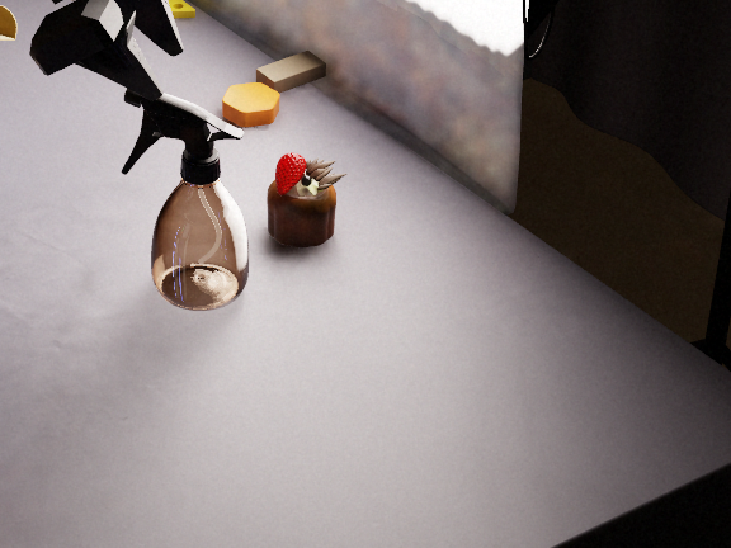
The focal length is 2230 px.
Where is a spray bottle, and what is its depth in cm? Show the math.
Location: (212, 218)
Endpoints: (152, 244), (248, 244)
Span in pixels = 248 - 152 = 96 px
Physical span ≈ 7.4 cm
Depth = focal length × physical span / span in pixels = 2230 × 7.4 / 96 = 171.9 cm
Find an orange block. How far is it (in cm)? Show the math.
Location: (246, 112)
Endpoints: (222, 104), (278, 104)
Span in pixels = 278 - 222 = 56 px
Physical span ≈ 4.9 cm
Depth = focal length × physical span / span in pixels = 2230 × 4.9 / 56 = 195.1 cm
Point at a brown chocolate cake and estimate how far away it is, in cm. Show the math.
Location: (301, 206)
Endpoints: (293, 246), (311, 162)
Span in pixels = √((311 - 293)² + (246 - 162)²) = 86 px
Physical span ≈ 7.0 cm
Depth = focal length × physical span / span in pixels = 2230 × 7.0 / 86 = 181.5 cm
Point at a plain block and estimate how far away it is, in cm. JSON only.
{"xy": [297, 66], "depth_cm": 200.9}
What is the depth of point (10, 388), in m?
1.651
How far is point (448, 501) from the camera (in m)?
1.576
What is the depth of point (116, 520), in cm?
154.3
